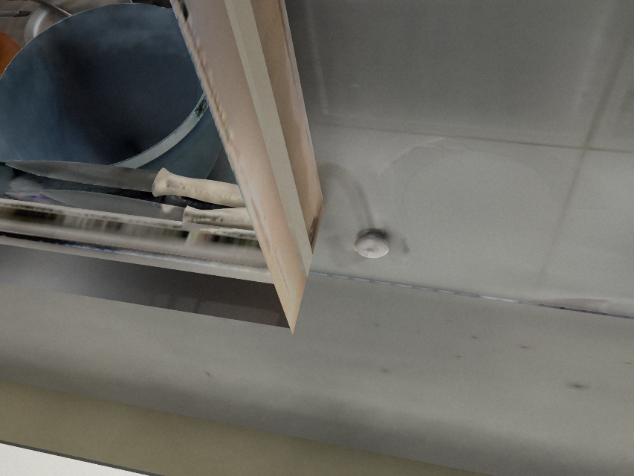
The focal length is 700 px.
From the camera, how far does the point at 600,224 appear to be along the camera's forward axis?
720 millimetres

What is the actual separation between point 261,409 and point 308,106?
44.11 inches

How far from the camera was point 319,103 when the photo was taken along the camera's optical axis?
2.134 feet

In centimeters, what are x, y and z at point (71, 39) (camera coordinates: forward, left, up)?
(108.9, 38.4, 31.0)

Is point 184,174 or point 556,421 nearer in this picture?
point 184,174

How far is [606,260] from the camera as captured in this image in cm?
77.5

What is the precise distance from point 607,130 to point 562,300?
0.328 meters

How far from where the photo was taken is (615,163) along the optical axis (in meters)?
0.634

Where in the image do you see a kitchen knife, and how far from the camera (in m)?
(208, 192), 0.790 m

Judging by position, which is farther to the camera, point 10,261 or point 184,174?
point 184,174

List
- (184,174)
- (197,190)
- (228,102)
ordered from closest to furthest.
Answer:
(228,102), (197,190), (184,174)

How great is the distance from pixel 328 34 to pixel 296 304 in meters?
0.286

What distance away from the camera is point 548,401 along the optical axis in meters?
1.186

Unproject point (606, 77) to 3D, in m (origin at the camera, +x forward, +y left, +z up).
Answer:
(0.550, -0.227, 0.126)

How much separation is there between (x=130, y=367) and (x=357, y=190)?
1.001m

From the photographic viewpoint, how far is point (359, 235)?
33.23 inches

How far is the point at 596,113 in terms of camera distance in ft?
1.922

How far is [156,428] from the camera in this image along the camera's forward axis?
6.091ft
